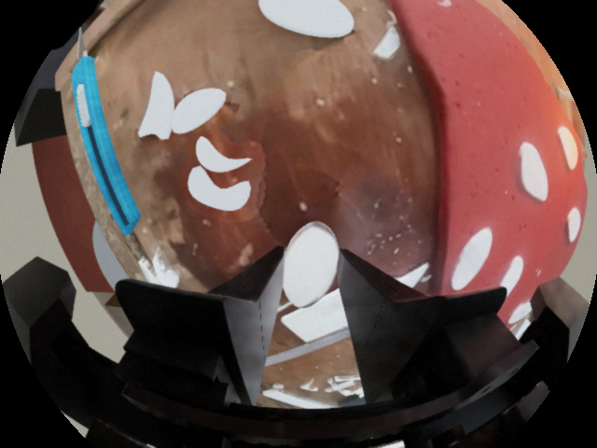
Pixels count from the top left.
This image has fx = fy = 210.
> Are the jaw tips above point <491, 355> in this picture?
Yes.
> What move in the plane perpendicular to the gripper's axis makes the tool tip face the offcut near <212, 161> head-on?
Left by 0.049 m and up by 0.050 m.
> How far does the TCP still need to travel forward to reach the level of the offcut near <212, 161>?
0.007 m.
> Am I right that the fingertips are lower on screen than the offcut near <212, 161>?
Yes.
